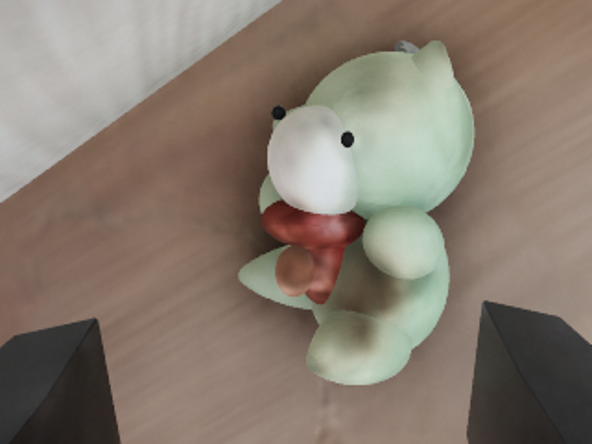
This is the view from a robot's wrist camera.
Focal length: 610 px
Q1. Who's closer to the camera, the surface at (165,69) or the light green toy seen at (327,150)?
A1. light green toy seen at (327,150)

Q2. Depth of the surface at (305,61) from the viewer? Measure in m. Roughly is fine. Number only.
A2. 0.15

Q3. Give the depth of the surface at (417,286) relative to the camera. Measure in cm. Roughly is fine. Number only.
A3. 12

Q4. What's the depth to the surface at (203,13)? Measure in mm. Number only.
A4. 117

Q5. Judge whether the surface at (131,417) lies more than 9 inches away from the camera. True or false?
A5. false

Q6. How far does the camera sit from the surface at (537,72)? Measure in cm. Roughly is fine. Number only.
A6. 14

